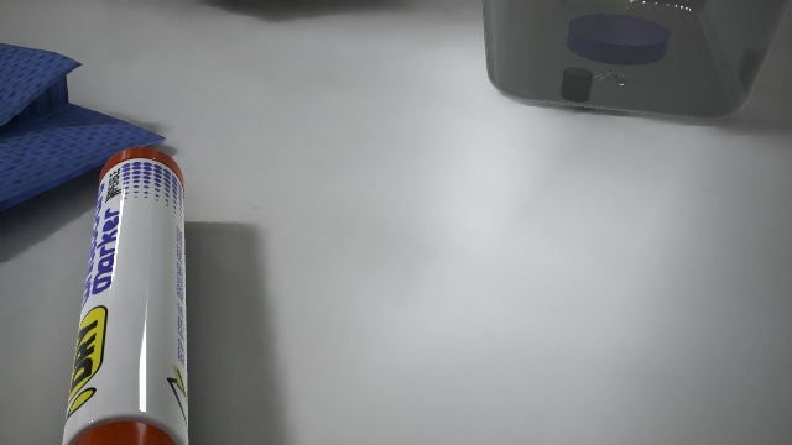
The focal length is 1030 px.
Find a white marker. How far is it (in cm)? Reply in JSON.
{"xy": [136, 309], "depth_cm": 17.7}
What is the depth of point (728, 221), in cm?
26.5
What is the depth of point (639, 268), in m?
0.24
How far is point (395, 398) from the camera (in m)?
0.19
